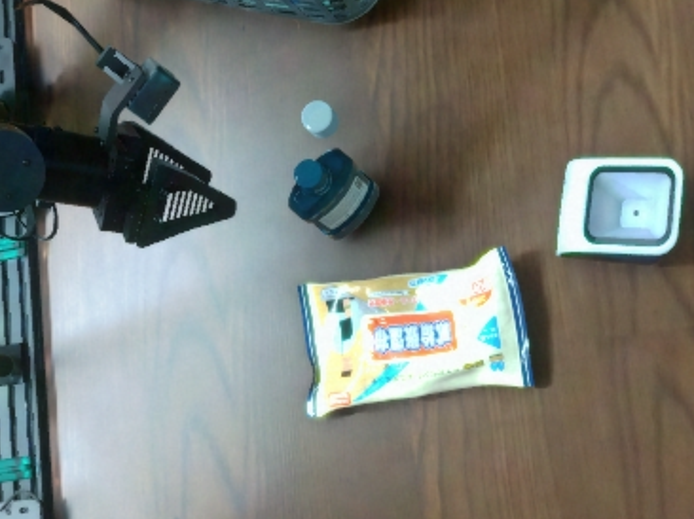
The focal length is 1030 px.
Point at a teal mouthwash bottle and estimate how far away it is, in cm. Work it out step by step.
Location: (330, 203)
Opposite edges: (303, 219), (356, 166)
Size in the image = sqrt((356 - 303)^2 + (219 - 166)^2) = 75 px
Actual size ≈ 6.8 cm
Distance = focal length * actual size / size in the image = 1030 * 6.8 / 75 = 93.4 cm
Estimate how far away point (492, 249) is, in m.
1.018
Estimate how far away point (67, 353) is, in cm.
109.8
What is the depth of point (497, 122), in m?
1.036
